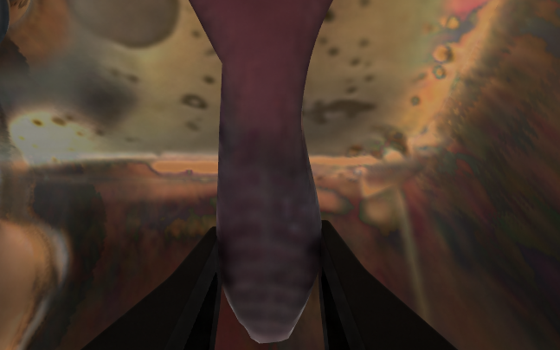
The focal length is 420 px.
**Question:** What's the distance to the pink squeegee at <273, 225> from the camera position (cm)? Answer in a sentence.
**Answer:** From the viewpoint of this photo, the pink squeegee at <273, 225> is 12.1 cm away.

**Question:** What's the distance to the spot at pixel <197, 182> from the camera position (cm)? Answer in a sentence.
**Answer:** From the viewpoint of this photo, the spot at pixel <197, 182> is 23.9 cm away.

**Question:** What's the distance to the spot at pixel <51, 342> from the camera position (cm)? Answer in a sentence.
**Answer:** From the viewpoint of this photo, the spot at pixel <51, 342> is 20.4 cm away.

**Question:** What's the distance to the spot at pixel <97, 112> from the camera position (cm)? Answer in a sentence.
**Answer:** From the viewpoint of this photo, the spot at pixel <97, 112> is 20.5 cm away.

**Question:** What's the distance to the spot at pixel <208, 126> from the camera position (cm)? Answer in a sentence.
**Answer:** From the viewpoint of this photo, the spot at pixel <208, 126> is 21.2 cm away.

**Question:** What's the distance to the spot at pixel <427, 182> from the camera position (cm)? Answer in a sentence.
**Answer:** From the viewpoint of this photo, the spot at pixel <427, 182> is 19.7 cm away.

